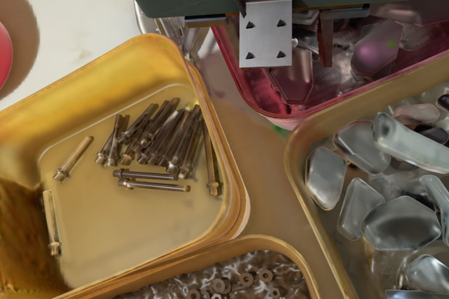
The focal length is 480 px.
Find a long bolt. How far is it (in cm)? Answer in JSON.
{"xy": [124, 155], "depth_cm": 40.3}
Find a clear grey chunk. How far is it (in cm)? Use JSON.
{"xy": [416, 219], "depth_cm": 29.9}
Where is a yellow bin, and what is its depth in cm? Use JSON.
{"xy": [322, 128], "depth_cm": 36.2}
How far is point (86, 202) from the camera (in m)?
0.41
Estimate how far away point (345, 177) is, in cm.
36.2
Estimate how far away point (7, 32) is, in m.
0.52
